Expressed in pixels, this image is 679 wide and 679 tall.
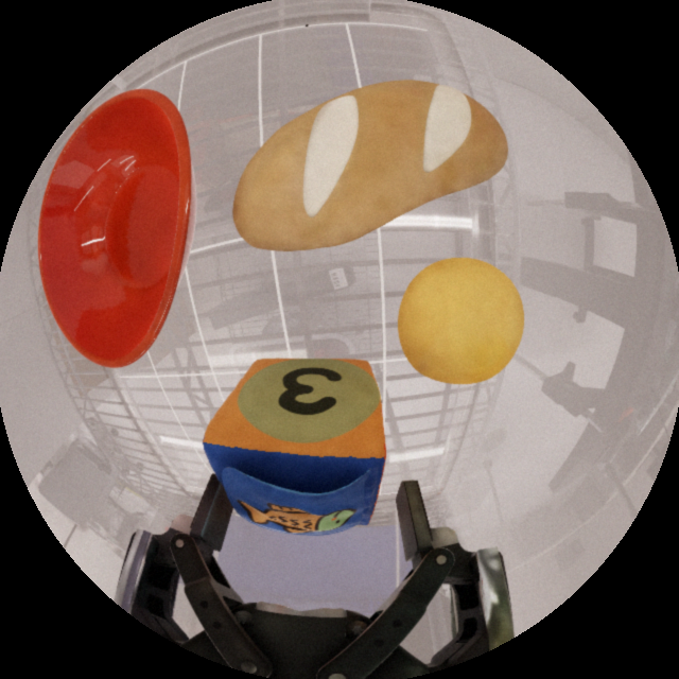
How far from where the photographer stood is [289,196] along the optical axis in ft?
0.237

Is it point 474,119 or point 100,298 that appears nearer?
point 474,119

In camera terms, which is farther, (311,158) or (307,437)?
(307,437)

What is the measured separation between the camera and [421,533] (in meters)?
0.069

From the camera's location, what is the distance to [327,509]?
0.077 meters

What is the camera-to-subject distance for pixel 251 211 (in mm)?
80

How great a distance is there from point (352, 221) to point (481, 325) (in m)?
0.061

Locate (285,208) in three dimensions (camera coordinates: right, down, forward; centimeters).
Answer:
(-1.9, -4.7, 7.6)

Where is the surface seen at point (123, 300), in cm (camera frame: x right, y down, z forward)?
(-15.4, -2.8, 11.9)

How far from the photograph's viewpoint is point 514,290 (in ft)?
0.268

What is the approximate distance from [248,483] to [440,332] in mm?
93

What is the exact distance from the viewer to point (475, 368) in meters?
0.086

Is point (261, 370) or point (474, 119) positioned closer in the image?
point (474, 119)

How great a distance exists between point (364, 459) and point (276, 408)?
4.2cm

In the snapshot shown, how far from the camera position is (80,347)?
0.088m

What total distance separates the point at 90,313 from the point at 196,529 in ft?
0.518

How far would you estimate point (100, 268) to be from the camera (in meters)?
0.110
